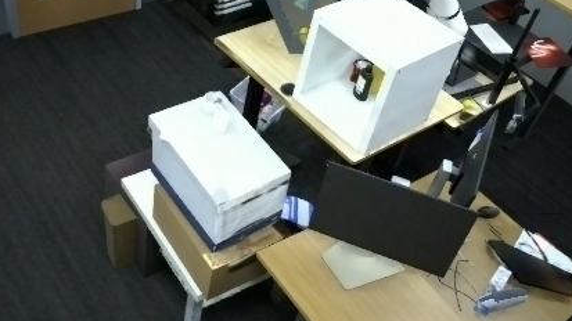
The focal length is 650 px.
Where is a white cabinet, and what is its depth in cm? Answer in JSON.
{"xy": [391, 26], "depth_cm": 238.2}
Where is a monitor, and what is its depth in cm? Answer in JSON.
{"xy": [468, 188], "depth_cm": 220.8}
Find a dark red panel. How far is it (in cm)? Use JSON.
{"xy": [551, 60], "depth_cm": 336.2}
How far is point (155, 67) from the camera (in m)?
4.384
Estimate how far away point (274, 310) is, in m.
3.141
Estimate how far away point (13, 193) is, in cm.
344.9
